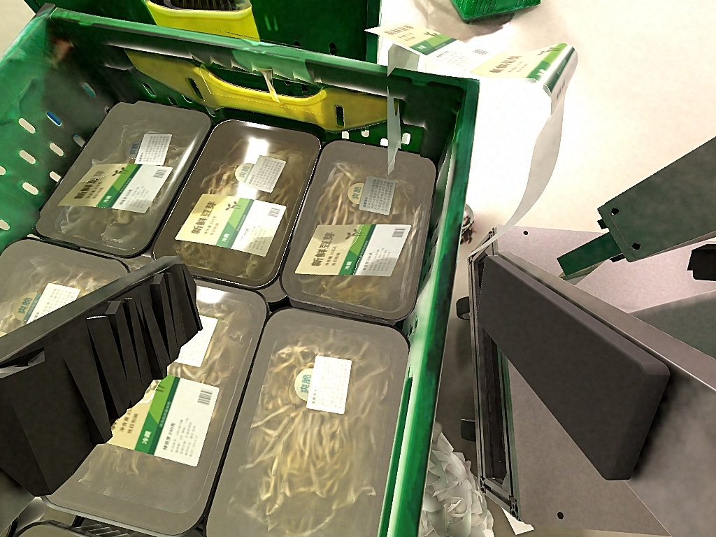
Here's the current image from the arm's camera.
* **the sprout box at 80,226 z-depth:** 30.7cm.
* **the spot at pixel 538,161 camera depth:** 27.9cm.
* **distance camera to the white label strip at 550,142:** 27.8cm.
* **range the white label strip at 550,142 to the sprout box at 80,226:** 44.3cm.
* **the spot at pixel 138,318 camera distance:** 6.1cm.
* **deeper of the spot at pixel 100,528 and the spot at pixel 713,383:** The spot at pixel 100,528.
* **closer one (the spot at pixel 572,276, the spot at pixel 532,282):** The spot at pixel 532,282.
